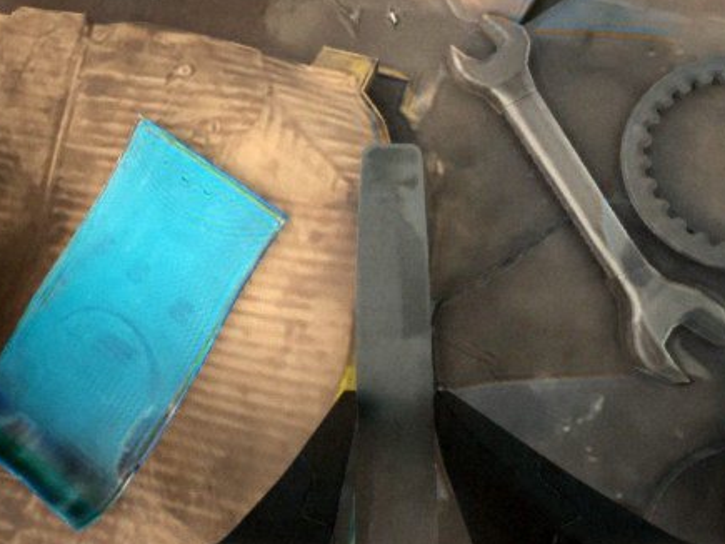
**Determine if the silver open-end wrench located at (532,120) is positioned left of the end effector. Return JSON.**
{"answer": false}

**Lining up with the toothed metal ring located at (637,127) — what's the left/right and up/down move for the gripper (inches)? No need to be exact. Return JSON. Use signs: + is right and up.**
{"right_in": 6, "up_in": 4}

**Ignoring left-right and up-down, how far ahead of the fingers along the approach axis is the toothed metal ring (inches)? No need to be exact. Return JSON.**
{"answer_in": 4}

